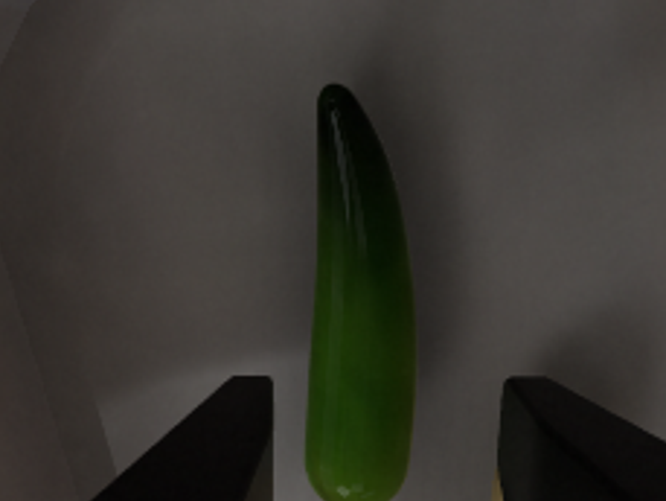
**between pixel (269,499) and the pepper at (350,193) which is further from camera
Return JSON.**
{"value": "pepper at (350,193)"}

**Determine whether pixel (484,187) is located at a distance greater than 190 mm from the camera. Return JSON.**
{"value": false}

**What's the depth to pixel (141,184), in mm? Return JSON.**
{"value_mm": 126}

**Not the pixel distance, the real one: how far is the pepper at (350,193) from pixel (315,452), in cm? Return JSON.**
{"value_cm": 3.1}

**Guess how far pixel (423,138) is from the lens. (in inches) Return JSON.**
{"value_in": 5.0}

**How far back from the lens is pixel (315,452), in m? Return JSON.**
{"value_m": 0.128}

